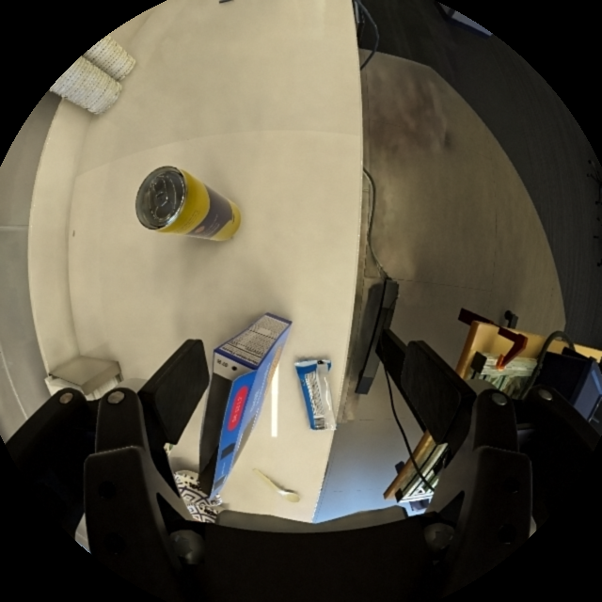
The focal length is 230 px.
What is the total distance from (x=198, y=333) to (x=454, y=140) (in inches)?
66.05

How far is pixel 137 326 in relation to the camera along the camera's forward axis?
0.321m

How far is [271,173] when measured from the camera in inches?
10.63

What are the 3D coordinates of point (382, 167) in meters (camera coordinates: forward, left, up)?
(1.025, -0.439, 0.718)

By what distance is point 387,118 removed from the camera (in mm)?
955

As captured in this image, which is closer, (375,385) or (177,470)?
(177,470)

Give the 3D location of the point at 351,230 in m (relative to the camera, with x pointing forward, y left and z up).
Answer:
(0.282, -0.066, 0.091)

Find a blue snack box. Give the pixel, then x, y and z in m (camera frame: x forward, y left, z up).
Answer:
(250, 361), at (0.167, 0.039, -0.047)

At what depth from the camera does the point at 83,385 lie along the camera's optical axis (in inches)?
9.31

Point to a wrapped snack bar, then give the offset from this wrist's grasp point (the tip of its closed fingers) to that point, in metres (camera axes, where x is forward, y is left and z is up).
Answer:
(321, 408), offset (0.214, -0.028, -0.138)

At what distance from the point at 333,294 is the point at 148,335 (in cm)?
31.1

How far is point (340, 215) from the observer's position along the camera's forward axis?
278 mm

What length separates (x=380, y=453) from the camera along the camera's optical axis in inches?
54.52

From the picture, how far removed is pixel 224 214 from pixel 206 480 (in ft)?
1.044

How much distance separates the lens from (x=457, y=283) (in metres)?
1.127

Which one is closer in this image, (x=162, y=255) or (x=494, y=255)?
(x=162, y=255)

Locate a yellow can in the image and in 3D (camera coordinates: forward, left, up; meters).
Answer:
(159,207), at (0.145, 0.112, 0.074)

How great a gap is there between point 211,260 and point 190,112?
262 mm

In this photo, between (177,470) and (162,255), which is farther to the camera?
(177,470)

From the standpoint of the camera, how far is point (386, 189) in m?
1.049
